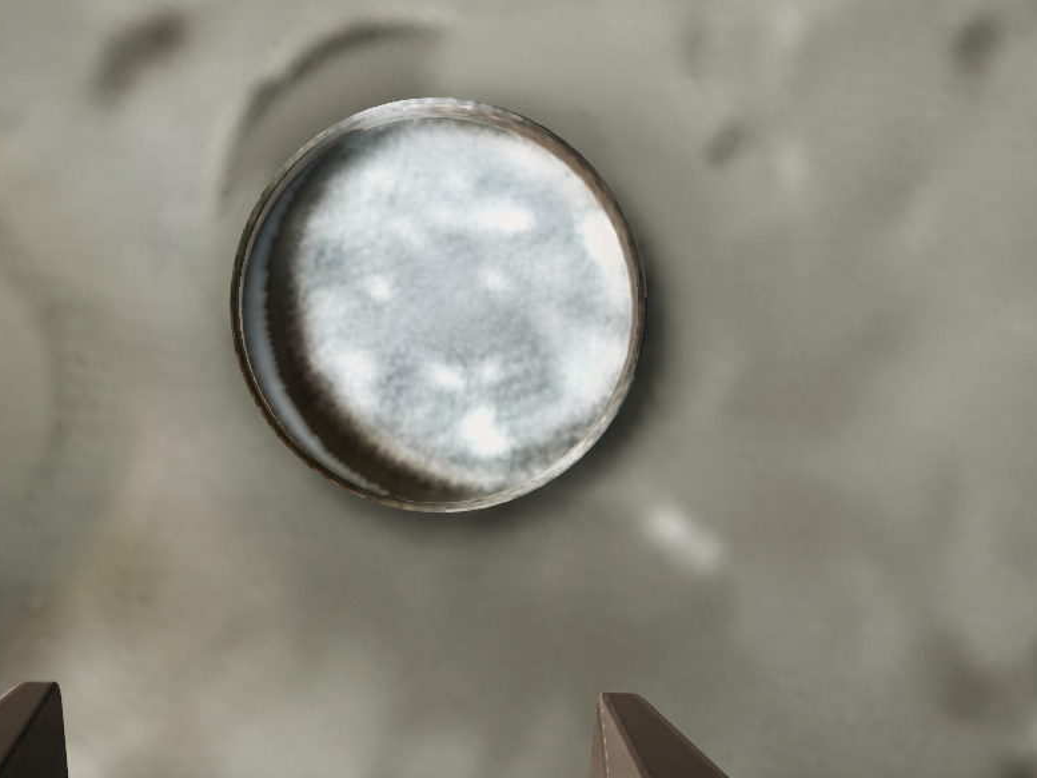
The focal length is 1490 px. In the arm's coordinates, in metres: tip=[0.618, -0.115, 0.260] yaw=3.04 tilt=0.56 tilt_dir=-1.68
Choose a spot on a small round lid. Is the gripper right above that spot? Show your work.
Small round lid: at (390, 247)
Spot straight below the gripper: (341, 574)
Error right in the image ≈ 0.010 m
Error up in the image ≈ 0.075 m
Image right, in the arm's axes = (cos(yaw), sin(yaw)) = (cos(3.04), sin(3.04)) = (-0.995, 0.101)
Image up, in the arm's axes = (-sin(yaw), cos(yaw)) = (-0.101, -0.995)
Move = error right * image right + error up * image up = 0.010 * (-0.995, 0.101) + 0.075 * (-0.101, -0.995) = (-0.018, -0.074) m
Goal = tip + move = (0.618, -0.115) + (-0.018, -0.074) = (0.600, -0.189) m
Length of the move = sqrt((-0.018)^2 + (-0.074)^2) = 0.076 m
Lined up (within 0.02 m)? 0.076 >= 0.02, so no
